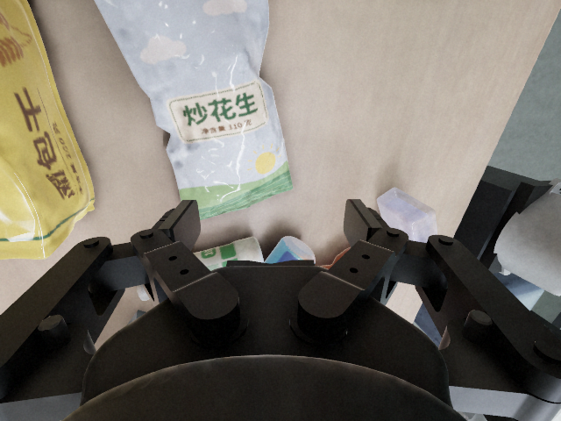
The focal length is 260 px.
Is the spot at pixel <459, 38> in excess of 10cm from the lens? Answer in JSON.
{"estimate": true}
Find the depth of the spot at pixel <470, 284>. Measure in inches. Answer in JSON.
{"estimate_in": 3.1}
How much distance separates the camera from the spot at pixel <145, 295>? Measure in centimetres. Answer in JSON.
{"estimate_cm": 23.1}
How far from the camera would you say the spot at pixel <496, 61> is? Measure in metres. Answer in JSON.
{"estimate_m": 0.282}
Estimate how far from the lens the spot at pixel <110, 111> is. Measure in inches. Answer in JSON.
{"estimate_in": 7.4}
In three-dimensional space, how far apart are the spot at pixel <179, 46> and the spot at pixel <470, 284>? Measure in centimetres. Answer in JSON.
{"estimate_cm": 18.5}
